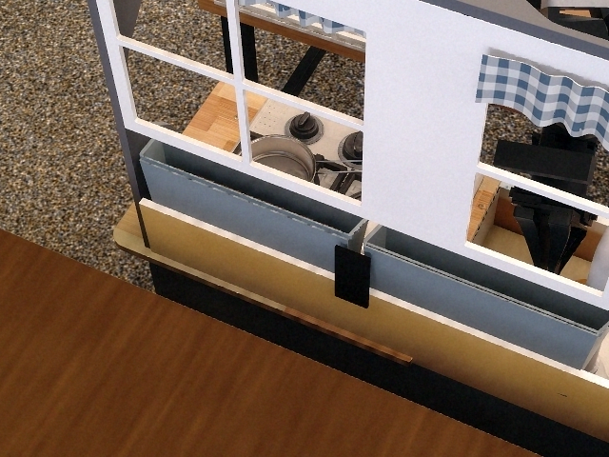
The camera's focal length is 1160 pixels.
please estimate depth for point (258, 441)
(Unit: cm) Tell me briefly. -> Looks like 105 cm.
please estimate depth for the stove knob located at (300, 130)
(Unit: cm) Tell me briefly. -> Looks like 142 cm.
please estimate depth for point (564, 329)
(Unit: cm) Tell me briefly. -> Looks like 110 cm.
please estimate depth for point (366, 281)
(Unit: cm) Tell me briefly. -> Looks like 117 cm.
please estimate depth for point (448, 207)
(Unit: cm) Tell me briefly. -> Looks like 103 cm.
